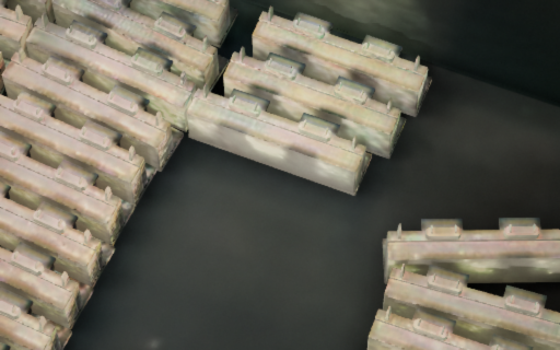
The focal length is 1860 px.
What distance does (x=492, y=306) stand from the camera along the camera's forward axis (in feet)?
2.79

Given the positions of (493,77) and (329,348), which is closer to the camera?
(329,348)

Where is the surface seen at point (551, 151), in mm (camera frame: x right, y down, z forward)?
(134, -12, 915)

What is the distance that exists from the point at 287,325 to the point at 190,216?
7.4cm

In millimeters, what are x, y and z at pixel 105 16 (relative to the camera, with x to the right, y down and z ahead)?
(-87, -78, 923)

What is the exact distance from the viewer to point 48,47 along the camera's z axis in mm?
915

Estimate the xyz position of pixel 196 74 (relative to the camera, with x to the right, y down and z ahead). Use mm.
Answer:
(-41, -49, 914)

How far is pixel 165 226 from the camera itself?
35.31 inches

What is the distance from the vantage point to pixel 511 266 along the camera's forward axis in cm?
86.5

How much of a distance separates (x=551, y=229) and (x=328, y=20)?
156 millimetres

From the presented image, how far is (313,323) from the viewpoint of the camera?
87.3 centimetres

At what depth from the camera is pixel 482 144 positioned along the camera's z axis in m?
0.92

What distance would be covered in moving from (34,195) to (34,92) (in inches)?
2.16

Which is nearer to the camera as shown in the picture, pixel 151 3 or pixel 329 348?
pixel 329 348

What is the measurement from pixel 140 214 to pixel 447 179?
15.1cm

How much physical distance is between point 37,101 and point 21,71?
0.02m

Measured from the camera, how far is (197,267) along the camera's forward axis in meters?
0.89

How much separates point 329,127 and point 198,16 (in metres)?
0.09

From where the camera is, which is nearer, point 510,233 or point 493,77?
point 510,233

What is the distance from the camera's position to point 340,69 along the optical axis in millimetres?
912

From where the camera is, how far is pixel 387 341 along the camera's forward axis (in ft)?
2.76
